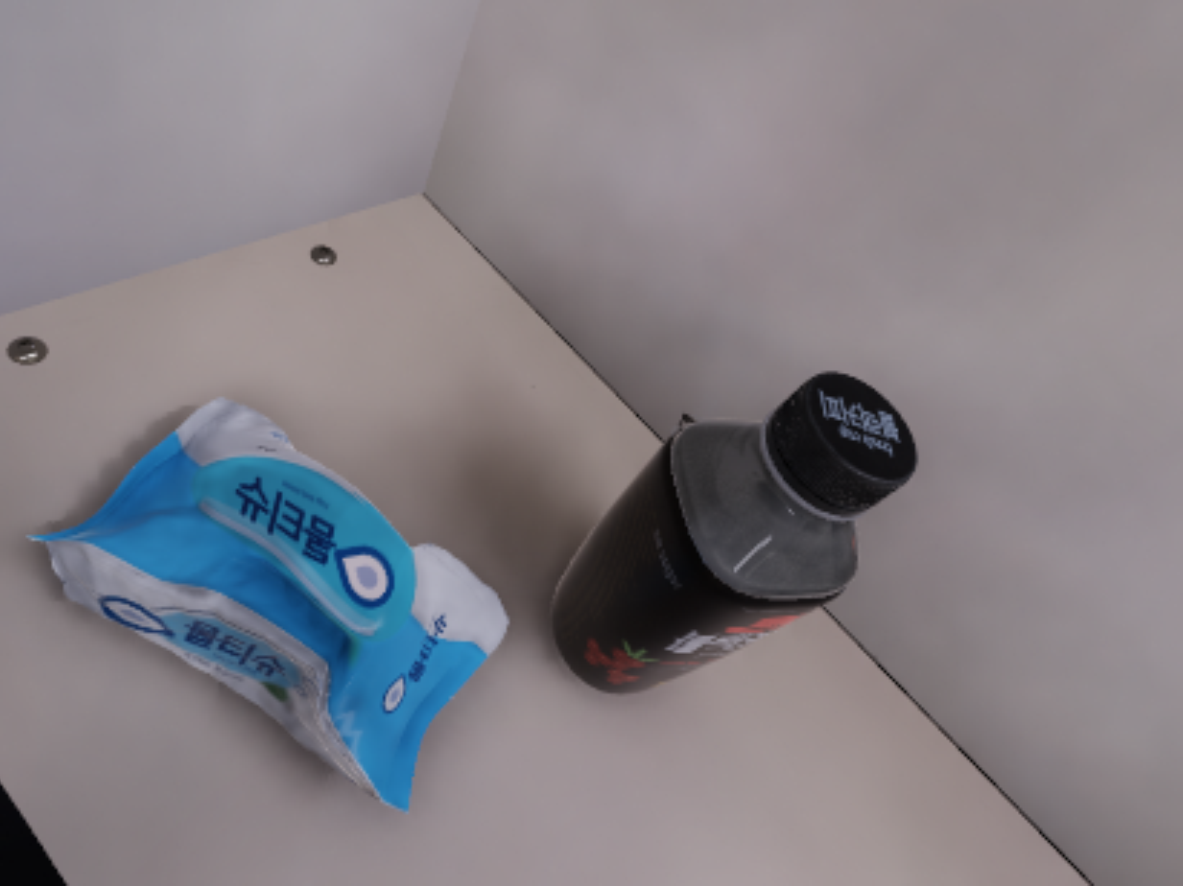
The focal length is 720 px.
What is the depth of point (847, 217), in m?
0.286
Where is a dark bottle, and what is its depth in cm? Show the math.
Location: (654, 599)
Edge pixels: (625, 489), (756, 641)
Span in the image = sqrt((756 - 625)**2 + (641 - 489)**2) = 201 px
Actual span ~ 6.9 cm
Depth = focal length * actual span / span in the image = 720 * 6.9 / 201 = 24.7 cm
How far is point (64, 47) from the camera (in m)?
0.237
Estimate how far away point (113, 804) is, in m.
0.222
